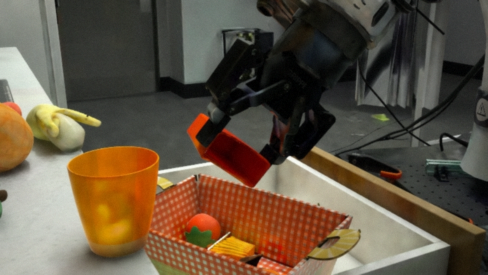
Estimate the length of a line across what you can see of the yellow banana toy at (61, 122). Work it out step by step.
True size ≈ 5.3 cm
Opposite edges: (52, 142), (69, 109)
Apparent size = √((69 - 52)² + (142 - 109)²) = 37 px
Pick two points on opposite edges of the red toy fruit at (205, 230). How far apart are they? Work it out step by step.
True size ≈ 5.1 cm
Opposite edges: (187, 224), (219, 236)
Apparent size = √((219 - 187)² + (236 - 224)²) = 34 px
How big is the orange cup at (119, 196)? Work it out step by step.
True size ≈ 10.3 cm
Opposite edges: (109, 147), (131, 253)
Apparent size = √((131 - 109)² + (253 - 147)²) = 108 px
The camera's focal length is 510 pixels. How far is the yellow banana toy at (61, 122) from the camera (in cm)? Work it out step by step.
Distance = focal length × true size / apparent size = 510 × 5.3 / 37 = 73.1 cm
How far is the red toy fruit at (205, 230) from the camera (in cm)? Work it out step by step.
Distance = focal length × true size / apparent size = 510 × 5.1 / 34 = 76.5 cm
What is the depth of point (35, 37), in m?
1.906
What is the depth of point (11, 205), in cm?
55.0
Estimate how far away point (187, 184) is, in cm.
78.3
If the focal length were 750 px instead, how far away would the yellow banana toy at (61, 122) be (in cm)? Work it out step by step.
Distance = focal length × true size / apparent size = 750 × 5.3 / 37 = 107.4 cm
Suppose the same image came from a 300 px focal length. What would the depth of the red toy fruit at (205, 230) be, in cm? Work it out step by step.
Distance = focal length × true size / apparent size = 300 × 5.1 / 34 = 45.0 cm
